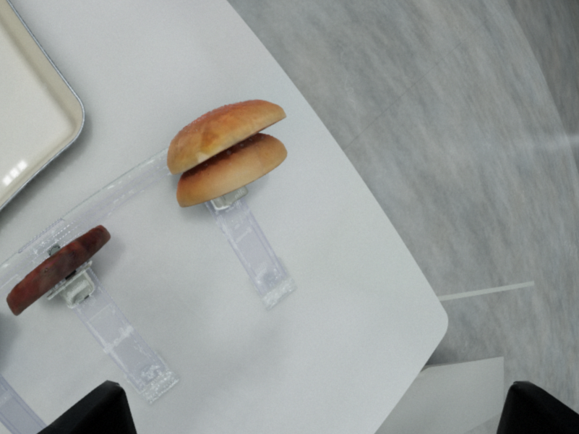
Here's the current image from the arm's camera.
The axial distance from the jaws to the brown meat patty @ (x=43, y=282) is 4 in.
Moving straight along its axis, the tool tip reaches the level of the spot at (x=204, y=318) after 9 in.
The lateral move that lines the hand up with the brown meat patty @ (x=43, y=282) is 6 in to the left.
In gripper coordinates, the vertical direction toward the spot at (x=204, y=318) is down.
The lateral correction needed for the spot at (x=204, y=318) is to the left.
